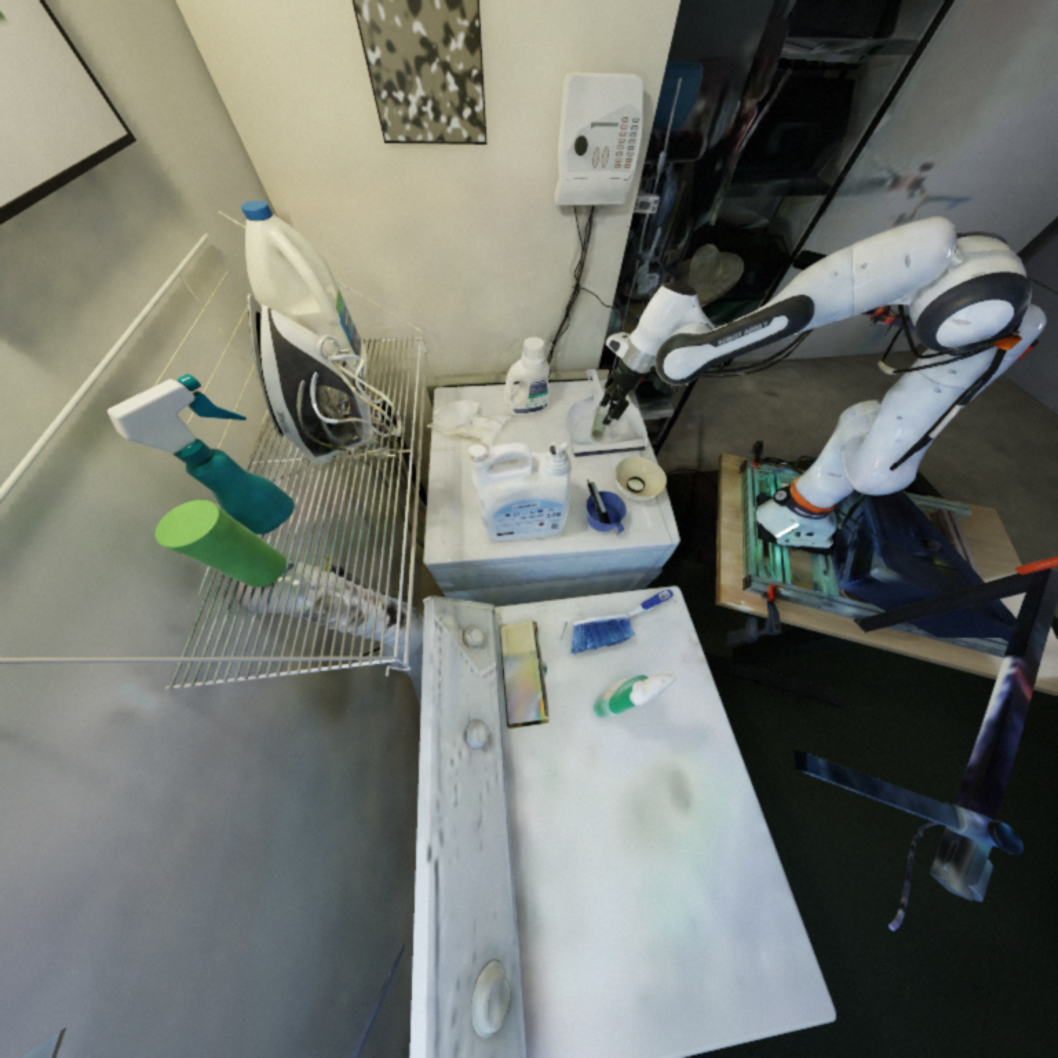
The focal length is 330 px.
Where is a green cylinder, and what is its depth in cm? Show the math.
Pixel: (186, 522)
Endpoints: (212, 567), (234, 518)
Size in the image = sqrt((234 - 212)^2 + (567 - 518)^2) = 54 px
True size ≈ 6.8 cm
Depth = focal length * true size / size in the image = 330 * 6.8 / 54 = 41.6 cm
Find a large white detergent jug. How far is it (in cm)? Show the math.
Pixel: (515, 488)
Endpoints: (478, 495), (568, 485)
Size in the image = sqrt((568 - 478)^2 + (495 - 485)^2) = 91 px
True size ≈ 20.6 cm
Depth = focal length * true size / size in the image = 330 * 20.6 / 91 = 74.7 cm
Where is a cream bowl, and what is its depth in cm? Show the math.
Pixel: (649, 477)
Endpoints: (614, 478), (666, 478)
Size in the image = 666 - 614 = 52 px
True size ≈ 14.2 cm
Depth = focal length * true size / size in the image = 330 * 14.2 / 52 = 90.1 cm
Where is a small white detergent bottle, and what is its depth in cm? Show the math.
Pixel: (524, 398)
Endpoints: (526, 363), (526, 415)
Size in the image = 415 - 363 = 52 px
True size ≈ 16.7 cm
Depth = focal length * true size / size in the image = 330 * 16.7 / 52 = 106.0 cm
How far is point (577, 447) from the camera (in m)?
1.02
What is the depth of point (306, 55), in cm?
63.9
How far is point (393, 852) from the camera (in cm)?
108.2
